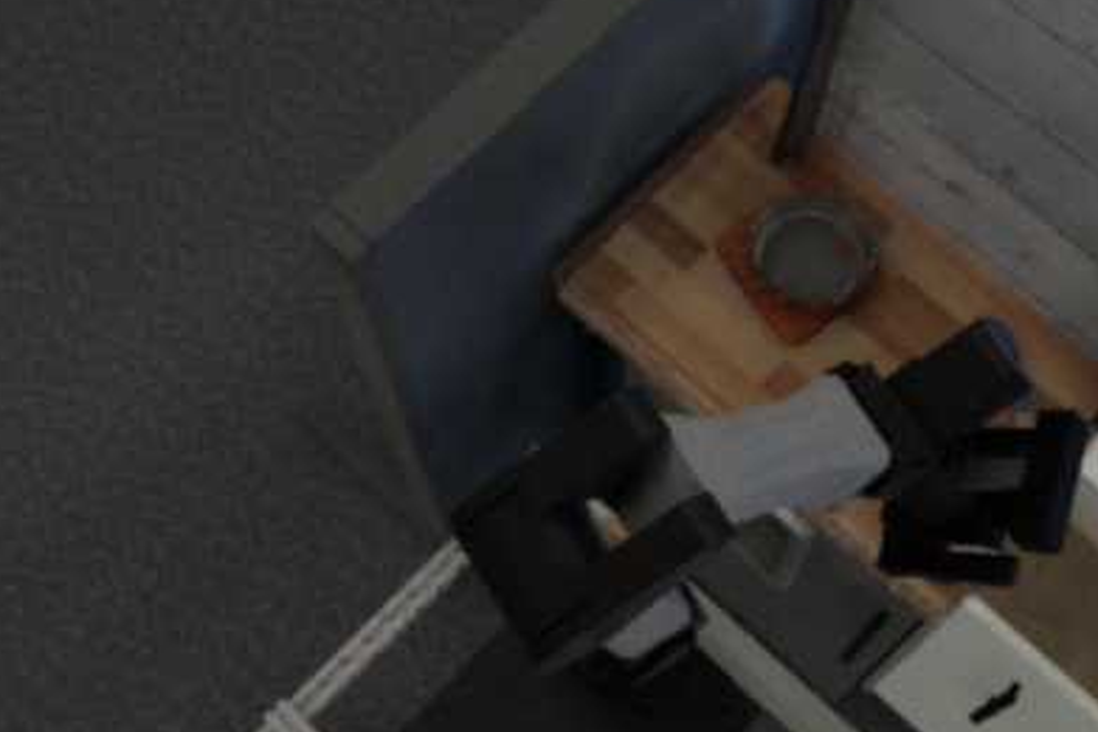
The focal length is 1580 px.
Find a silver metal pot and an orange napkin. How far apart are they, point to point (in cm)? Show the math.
Silver metal pot: at (795, 282), depth ≈ 126.5 cm
Orange napkin: at (798, 333), depth ≈ 124.8 cm
Difference across the image ≈ 4.1 cm
Depth difference = 126.5 − 124.8 = 1.7 cm
Total distance = √(difference across the image² + depth difference²) = √(4.1² + 1.7²) = 4.4 cm
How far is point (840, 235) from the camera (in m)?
1.279
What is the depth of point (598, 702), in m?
1.159
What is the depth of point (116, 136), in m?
1.982
